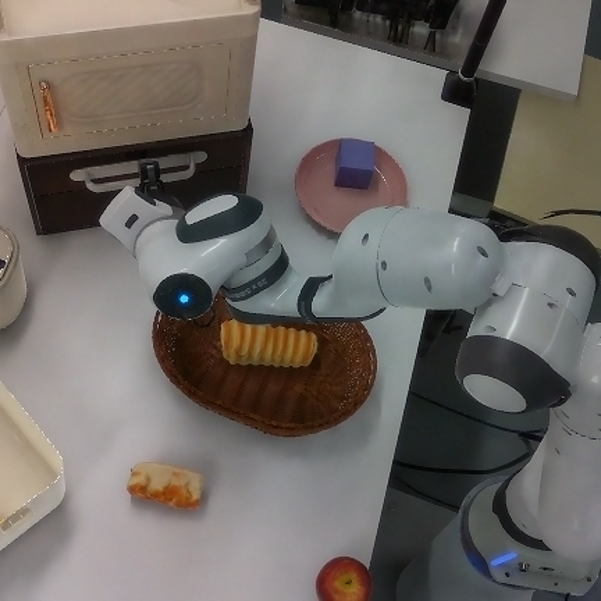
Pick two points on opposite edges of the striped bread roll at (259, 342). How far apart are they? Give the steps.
Real size ~ 14.9 cm
Edges: (221, 340), (317, 346)
Size in the image = sqrt((317 - 221)**2 + (346 - 340)**2) = 96 px
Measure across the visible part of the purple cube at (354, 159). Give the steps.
Real size ~ 8.2 cm
Edges: (352, 187), (357, 140)
Size in the image = sqrt((357 - 352)**2 + (187 - 140)**2) = 47 px
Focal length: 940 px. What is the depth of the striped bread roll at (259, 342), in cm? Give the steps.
Distance from the camera = focal length * real size / size in the image = 940 * 14.9 / 96 = 145.9 cm
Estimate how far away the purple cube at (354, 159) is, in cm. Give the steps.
Distance from the camera = focal length * real size / size in the image = 940 * 8.2 / 47 = 164.0 cm
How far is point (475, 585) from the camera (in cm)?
158.1
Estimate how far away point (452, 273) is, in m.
0.947
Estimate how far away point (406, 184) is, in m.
1.635
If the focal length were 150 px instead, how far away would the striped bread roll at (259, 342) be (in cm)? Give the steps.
Distance from the camera = focal length * real size / size in the image = 150 * 14.9 / 96 = 23.3 cm
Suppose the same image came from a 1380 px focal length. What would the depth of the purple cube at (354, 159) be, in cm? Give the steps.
Distance from the camera = focal length * real size / size in the image = 1380 * 8.2 / 47 = 240.8 cm
